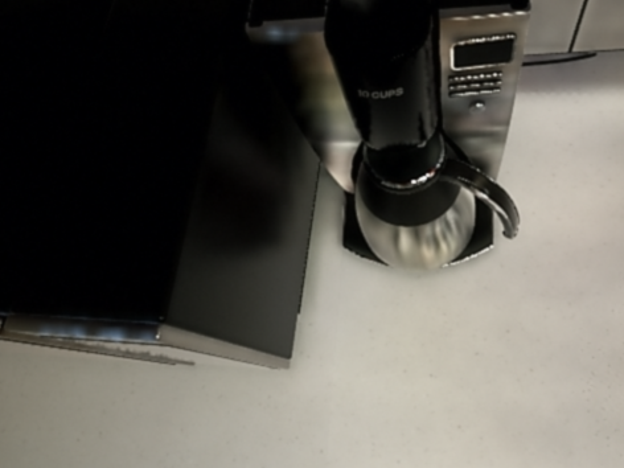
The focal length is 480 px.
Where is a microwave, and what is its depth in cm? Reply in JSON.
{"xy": [16, 197], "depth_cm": 38.6}
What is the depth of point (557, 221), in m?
0.65
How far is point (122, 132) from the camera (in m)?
0.39
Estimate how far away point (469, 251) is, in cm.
64.0
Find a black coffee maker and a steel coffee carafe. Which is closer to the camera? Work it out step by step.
Black coffee maker: pixel (364, 12), depth ≈ 35.6 cm
Steel coffee carafe: pixel (442, 226), depth ≈ 53.8 cm
Compare the depths: 35.6 < 53.8
Closer to the camera: black coffee maker
